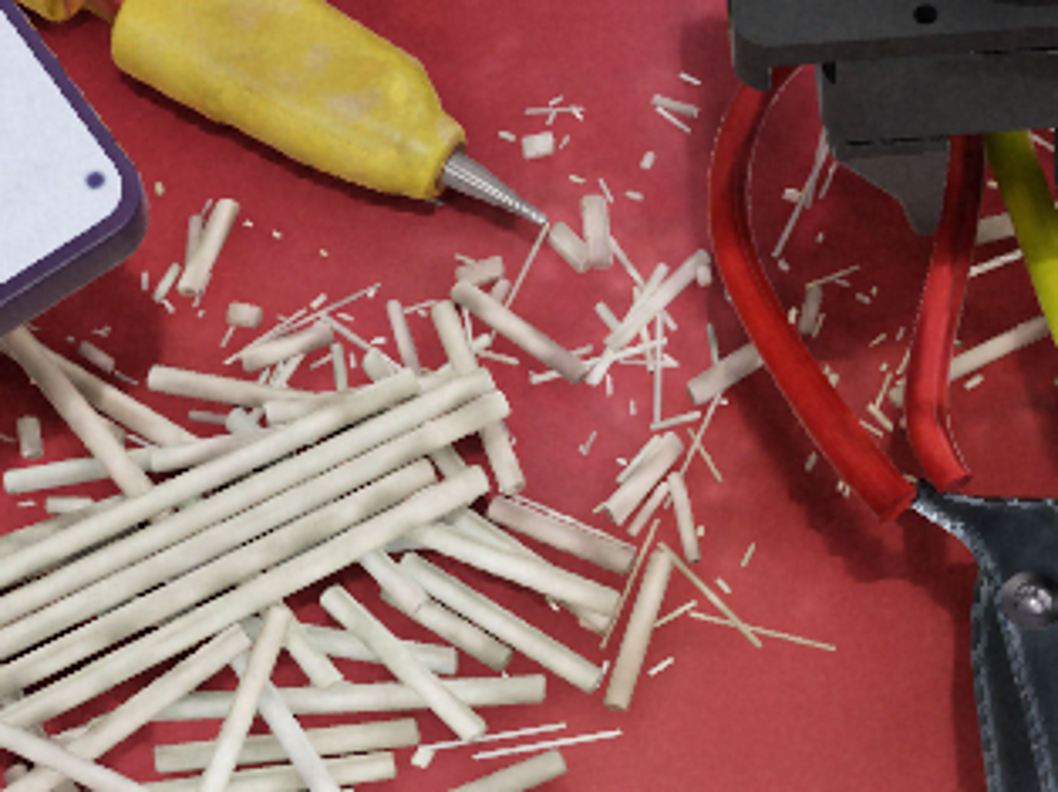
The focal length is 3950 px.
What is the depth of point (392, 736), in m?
0.75
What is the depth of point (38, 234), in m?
0.70
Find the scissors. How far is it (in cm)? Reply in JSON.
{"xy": [1029, 581], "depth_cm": 69.9}
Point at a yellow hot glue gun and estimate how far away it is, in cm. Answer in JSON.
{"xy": [267, 65], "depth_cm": 78.2}
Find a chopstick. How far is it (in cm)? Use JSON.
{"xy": [237, 604], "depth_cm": 74.8}
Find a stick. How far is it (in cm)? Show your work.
Location: (230, 210)
Opposite edges: (183, 295), (232, 199)
Apparent size = sqrt((232 - 183)**2 + (295 - 199)**2) = 108 px
Real size ~ 2.2 cm
Depth = focal length * real size / apparent size = 3950 * 2.2 / 108 = 80.5 cm
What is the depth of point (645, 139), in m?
0.80
